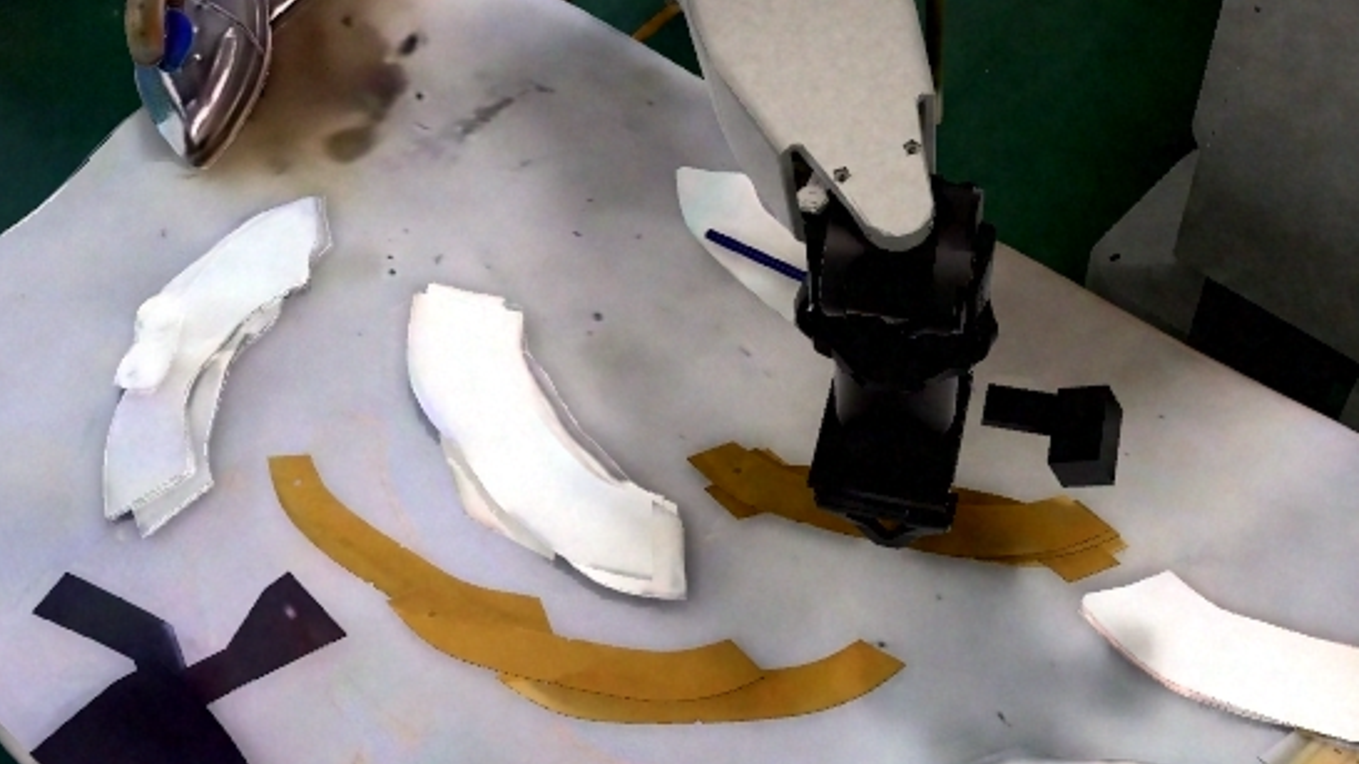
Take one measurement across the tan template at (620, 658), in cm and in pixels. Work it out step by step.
Actual size: about 20.6 cm
Endpoints: (398, 616), (751, 683)
Size in pixels = sqrt((751 - 398)^2 + (683 - 616)^2) = 359 px
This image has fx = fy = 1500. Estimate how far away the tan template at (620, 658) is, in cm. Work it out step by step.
Depth = focal length * actual size / size in pixels = 1500 * 20.6 / 359 = 86.1 cm
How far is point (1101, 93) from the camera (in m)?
2.048
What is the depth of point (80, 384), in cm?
101.4
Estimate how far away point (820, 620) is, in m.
0.831
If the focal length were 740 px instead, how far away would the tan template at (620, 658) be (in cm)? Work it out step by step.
Depth = focal length * actual size / size in pixels = 740 * 20.6 / 359 = 42.5 cm
